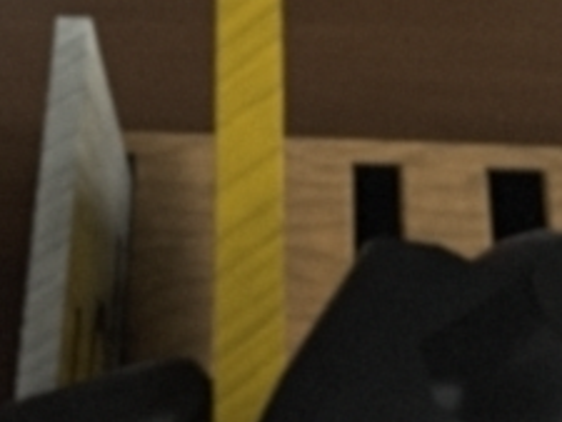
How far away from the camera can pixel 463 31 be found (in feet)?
0.987

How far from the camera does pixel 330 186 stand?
24.3cm

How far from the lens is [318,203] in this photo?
0.794 ft

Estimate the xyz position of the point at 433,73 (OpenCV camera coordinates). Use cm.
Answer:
(4.7, -4.3, 29.6)

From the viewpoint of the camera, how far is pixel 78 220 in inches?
6.39

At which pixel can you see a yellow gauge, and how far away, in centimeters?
(253, 161), 11.5 centimeters

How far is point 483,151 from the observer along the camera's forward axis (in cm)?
24.9

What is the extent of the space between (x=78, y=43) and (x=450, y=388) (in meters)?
0.128

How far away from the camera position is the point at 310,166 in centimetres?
24.5

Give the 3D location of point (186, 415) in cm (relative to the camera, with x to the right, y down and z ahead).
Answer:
(-1.1, 2.4, 11.4)

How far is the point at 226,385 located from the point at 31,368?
49mm

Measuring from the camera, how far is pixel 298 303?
0.770 ft

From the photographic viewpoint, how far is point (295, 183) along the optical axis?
9.57 inches

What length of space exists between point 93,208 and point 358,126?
12.6cm
